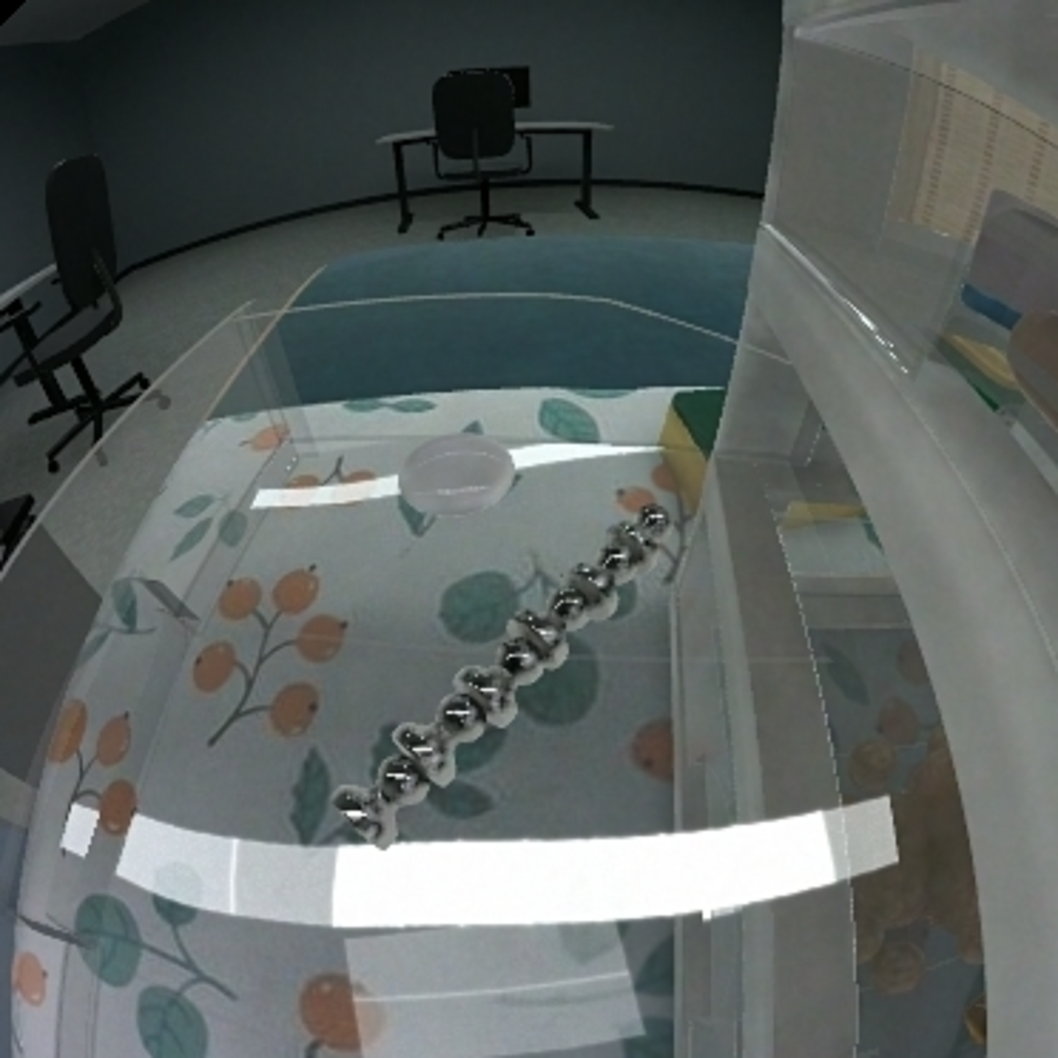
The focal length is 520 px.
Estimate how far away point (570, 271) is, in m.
0.437
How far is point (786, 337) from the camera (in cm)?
7.8
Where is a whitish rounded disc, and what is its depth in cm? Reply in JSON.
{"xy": [447, 487], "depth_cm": 10.8}
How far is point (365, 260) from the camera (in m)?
0.497
